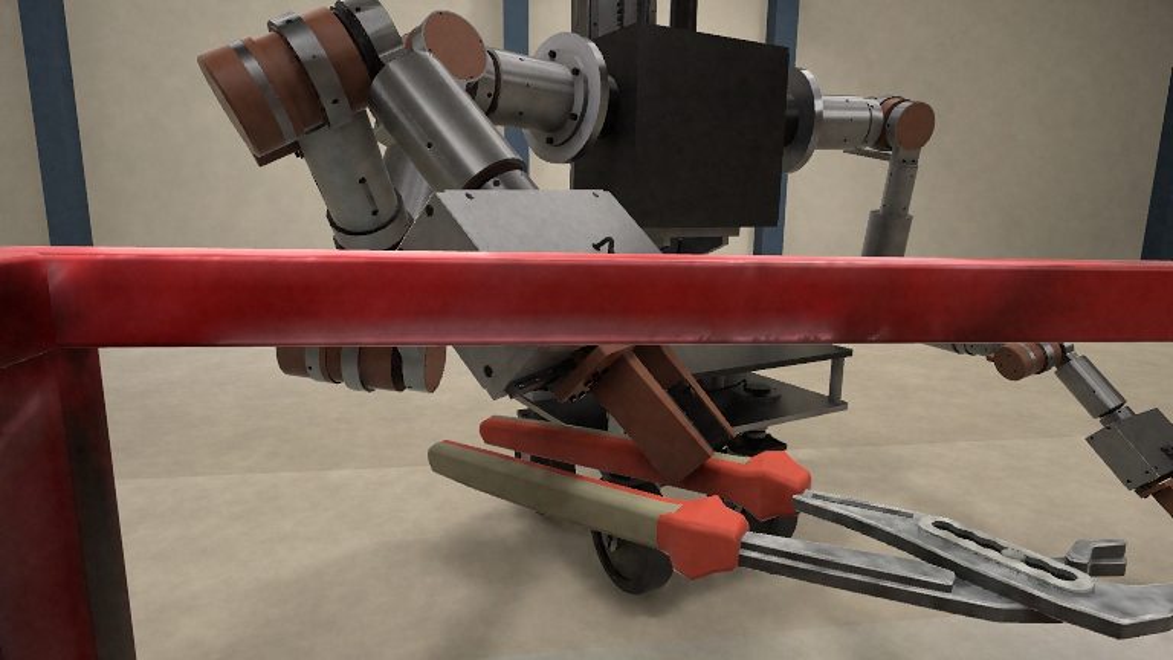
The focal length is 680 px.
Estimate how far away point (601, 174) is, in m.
1.026
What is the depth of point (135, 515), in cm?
131.9
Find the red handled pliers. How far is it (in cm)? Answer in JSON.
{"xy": [1068, 584], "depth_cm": 21.8}
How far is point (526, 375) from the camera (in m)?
0.290
